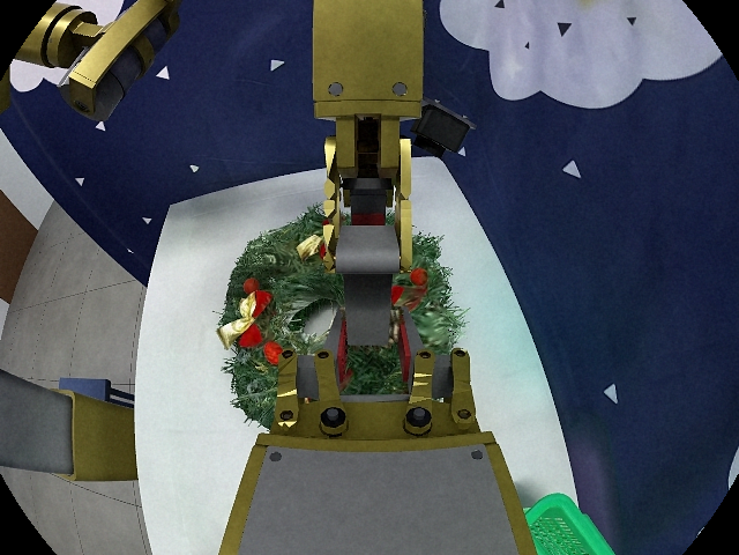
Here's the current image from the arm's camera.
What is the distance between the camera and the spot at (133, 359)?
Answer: 104.9cm
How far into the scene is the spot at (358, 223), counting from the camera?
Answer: 18.9cm
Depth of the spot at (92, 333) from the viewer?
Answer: 109.5cm
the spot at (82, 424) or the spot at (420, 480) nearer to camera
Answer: the spot at (420, 480)
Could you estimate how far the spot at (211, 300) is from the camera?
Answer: 40.7cm
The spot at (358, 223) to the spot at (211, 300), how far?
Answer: 33.3cm
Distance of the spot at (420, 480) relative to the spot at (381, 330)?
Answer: 8.7cm
